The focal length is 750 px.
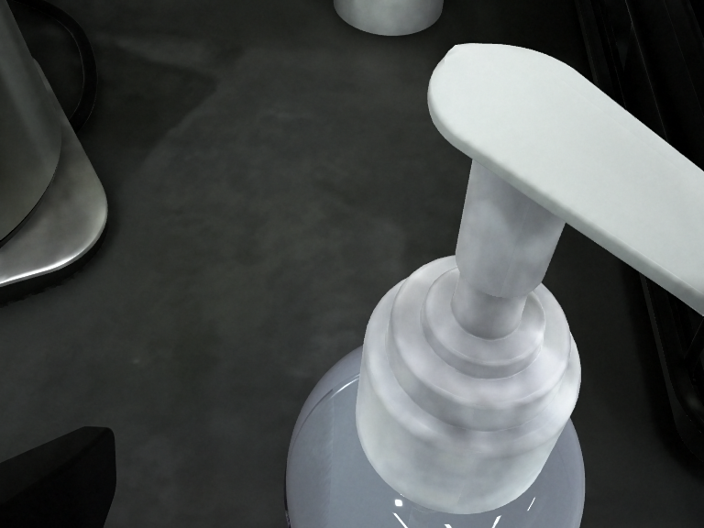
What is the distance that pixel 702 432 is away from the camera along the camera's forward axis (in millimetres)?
227

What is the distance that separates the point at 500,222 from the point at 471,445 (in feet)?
0.094

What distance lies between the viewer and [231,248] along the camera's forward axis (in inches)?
12.72

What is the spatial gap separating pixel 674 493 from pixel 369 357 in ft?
0.713

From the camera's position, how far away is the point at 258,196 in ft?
1.125

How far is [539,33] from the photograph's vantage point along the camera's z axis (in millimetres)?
433

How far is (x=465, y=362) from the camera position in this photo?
0.263ft

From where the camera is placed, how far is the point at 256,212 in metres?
0.337

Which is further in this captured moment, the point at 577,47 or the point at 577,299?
the point at 577,47

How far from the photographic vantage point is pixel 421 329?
85 millimetres

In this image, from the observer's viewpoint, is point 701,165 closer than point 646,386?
Yes

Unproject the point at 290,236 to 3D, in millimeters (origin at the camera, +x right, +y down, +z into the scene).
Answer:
(-27, -12, 329)

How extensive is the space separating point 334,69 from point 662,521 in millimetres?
270

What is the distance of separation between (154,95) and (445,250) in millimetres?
173

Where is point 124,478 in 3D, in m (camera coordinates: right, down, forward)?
(-0.079, 0.074, 0.258)

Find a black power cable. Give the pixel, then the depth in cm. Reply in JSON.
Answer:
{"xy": [88, 51], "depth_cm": 39.3}

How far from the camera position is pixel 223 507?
0.829 ft

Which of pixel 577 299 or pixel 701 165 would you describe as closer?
pixel 701 165
